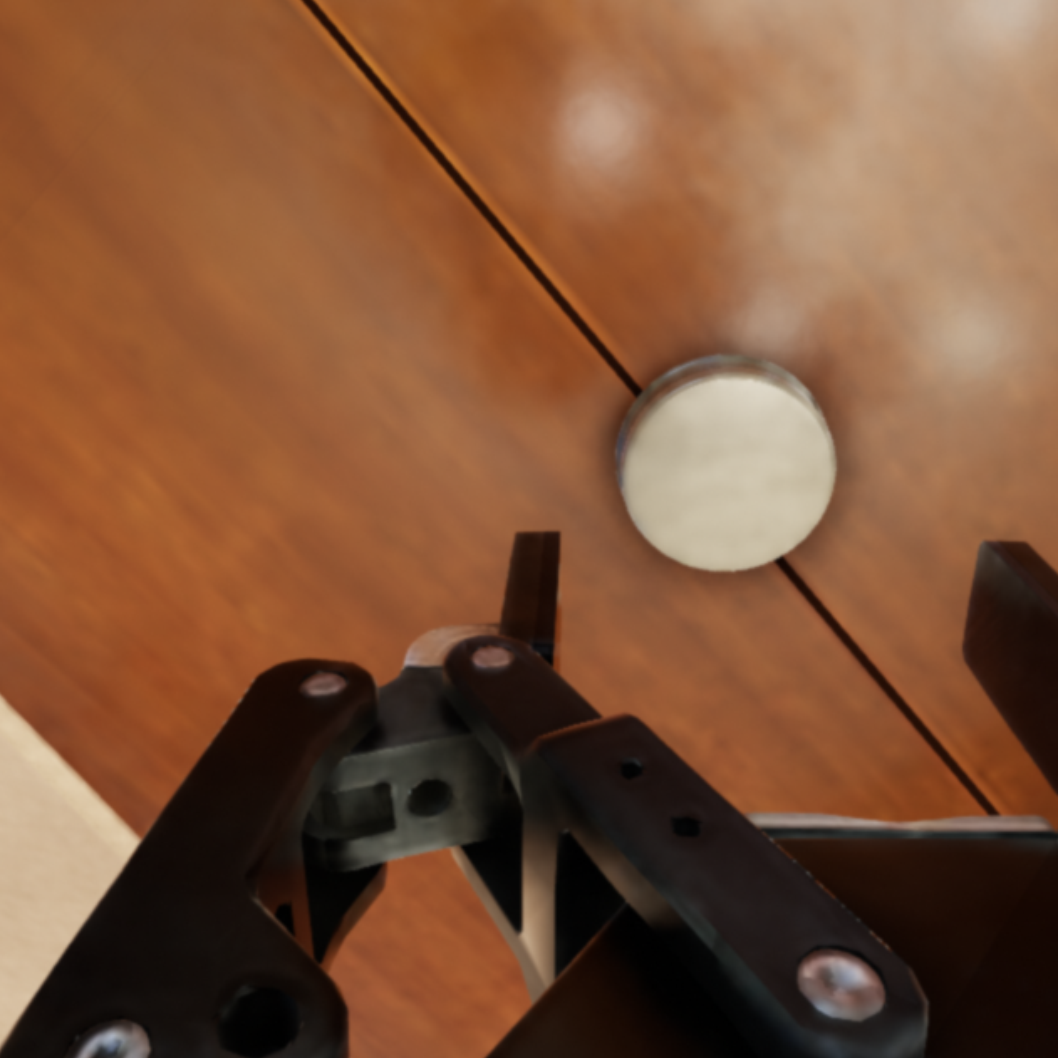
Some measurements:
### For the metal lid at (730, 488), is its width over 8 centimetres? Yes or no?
no

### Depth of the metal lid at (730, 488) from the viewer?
21.1 centimetres

